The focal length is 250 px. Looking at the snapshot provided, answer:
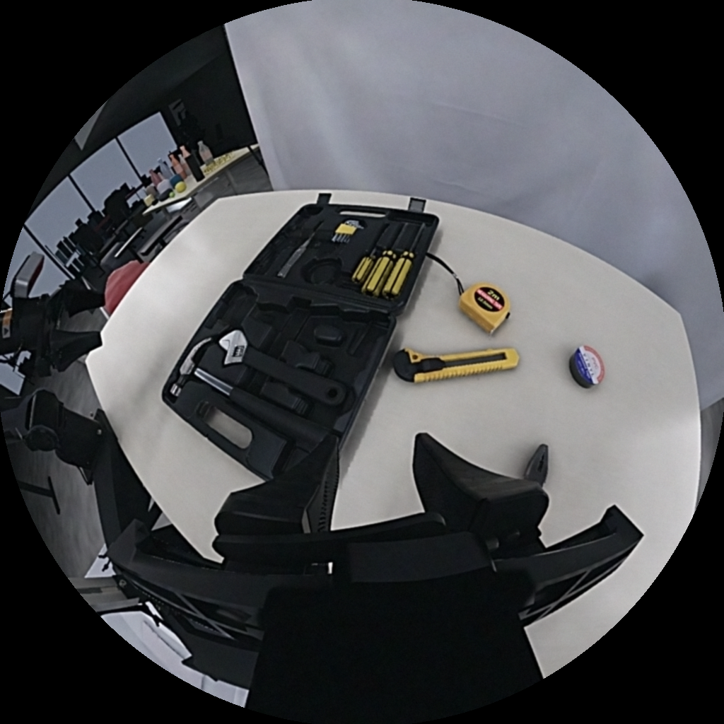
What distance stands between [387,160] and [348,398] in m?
0.769

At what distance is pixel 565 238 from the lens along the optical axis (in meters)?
0.503

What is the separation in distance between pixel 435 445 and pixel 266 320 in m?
0.291

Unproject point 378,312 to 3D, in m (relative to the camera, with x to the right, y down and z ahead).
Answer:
(0.019, -0.057, 0.282)

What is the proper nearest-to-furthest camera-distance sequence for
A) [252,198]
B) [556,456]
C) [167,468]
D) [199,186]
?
[556,456] → [167,468] → [252,198] → [199,186]

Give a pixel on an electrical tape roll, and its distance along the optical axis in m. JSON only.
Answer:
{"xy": [591, 373], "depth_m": 0.213}

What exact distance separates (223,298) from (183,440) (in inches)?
8.57

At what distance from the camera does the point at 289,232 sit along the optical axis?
404mm

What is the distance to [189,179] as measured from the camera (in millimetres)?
1098

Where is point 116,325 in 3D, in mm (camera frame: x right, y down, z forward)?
(-658, -98, 440)

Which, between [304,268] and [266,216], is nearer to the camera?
[304,268]

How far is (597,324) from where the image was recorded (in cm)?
25.6

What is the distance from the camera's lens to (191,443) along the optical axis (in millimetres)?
266

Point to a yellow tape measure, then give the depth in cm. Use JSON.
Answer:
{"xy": [489, 305], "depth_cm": 26.9}

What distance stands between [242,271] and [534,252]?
51.8cm

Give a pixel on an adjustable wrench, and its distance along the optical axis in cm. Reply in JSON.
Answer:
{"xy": [237, 349], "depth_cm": 28.4}

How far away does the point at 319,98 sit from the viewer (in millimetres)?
466

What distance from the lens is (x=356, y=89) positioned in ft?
1.358

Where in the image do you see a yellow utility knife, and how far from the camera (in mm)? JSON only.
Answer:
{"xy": [419, 368], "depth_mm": 262}

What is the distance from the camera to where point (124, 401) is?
31.8 centimetres

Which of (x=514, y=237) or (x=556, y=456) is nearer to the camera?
(x=556, y=456)
